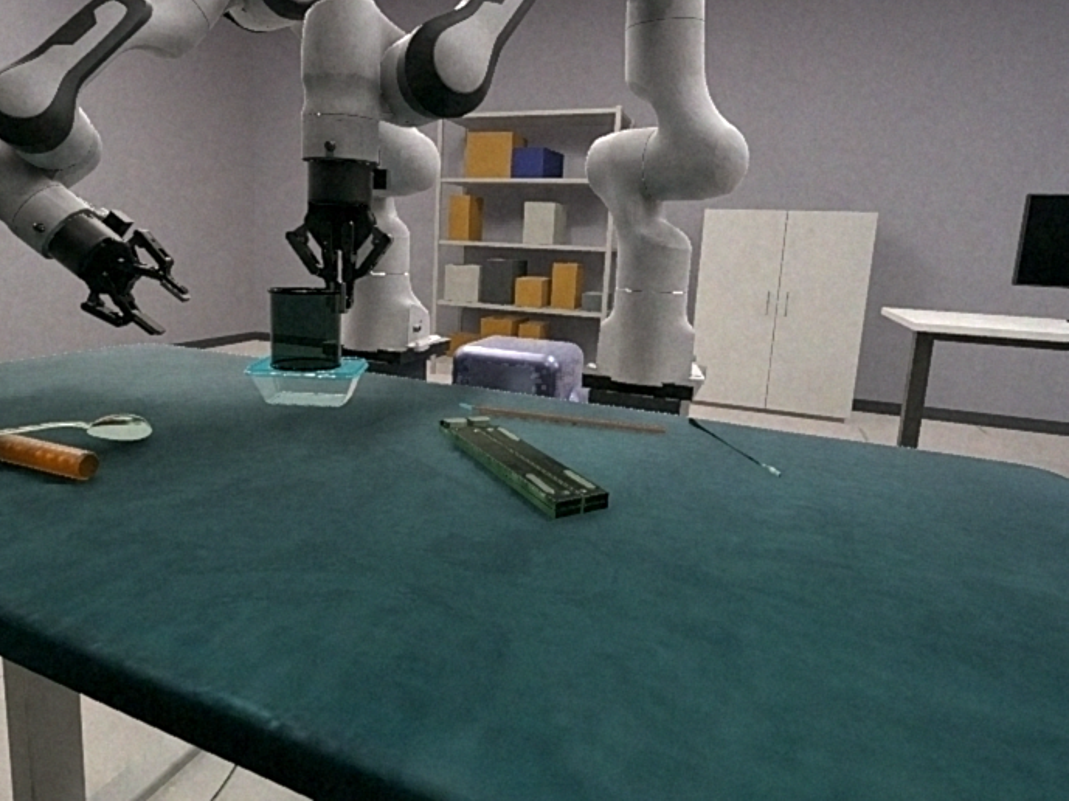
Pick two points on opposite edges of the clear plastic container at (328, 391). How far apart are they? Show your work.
Physical size ≈ 11.9 cm
Opposite edges: (261, 394), (355, 385)
Size in the image = √((355 − 261)² + (394 − 385)²) = 94 px
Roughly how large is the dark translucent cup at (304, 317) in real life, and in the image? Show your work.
Physical size ≈ 9.8 cm
Opposite edges: (304, 287), (304, 372)
Size in the image = 372 − 287 = 85 px
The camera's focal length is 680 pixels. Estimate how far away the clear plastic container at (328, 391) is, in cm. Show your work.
Depth = focal length × physical size ÷ size in the image = 680 × 11.9 ÷ 94 = 86.1 cm
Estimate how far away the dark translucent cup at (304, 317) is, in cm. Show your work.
Depth = focal length × physical size ÷ size in the image = 680 × 9.8 ÷ 85 = 78.4 cm
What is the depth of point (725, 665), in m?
0.365
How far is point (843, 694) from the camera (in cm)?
34.5
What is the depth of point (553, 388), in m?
1.186
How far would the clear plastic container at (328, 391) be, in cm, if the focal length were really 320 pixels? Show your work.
Depth = focal length × physical size ÷ size in the image = 320 × 11.9 ÷ 94 = 40.5 cm
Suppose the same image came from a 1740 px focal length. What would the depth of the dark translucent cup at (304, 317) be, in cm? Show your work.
Depth = focal length × physical size ÷ size in the image = 1740 × 9.8 ÷ 85 = 200.6 cm
